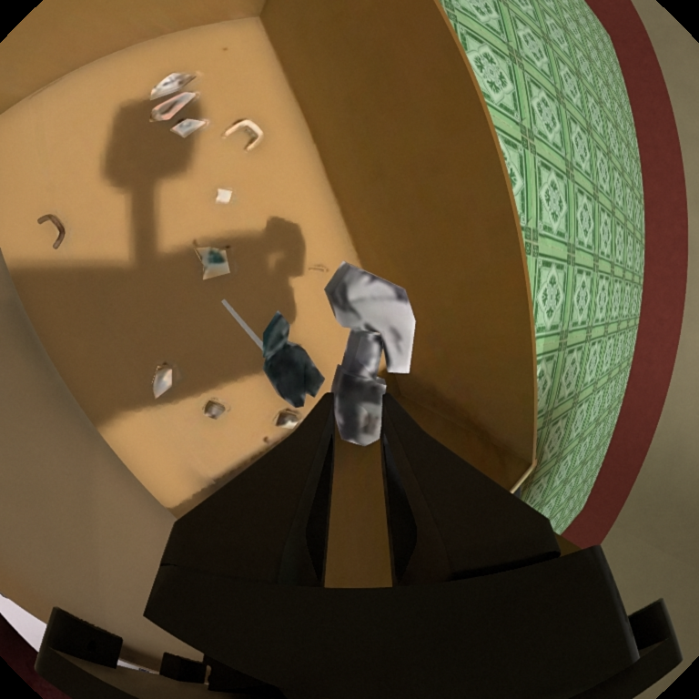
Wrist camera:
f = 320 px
- The spot at (124, 182) — depth (cm)? No need to be exact.
= 12
- What's the distance from my viewpoint to the spot at (362, 300) (cm)? No need to be exact.
= 10
- I want to know how far the spot at (491, 170) is from the camera. (Unit: cm) No need to be exact.
= 9
- In this photo, does the spot at (60, 368) lie less than 7 centimetres from the point the shot was taken from? Reply YES or NO.
= NO.
- Depth reading at the spot at (157, 247) (cm)? No need to be exact.
= 14
- Report the depth value at the spot at (25, 228). (Unit: cm) No need to be exact.
= 9
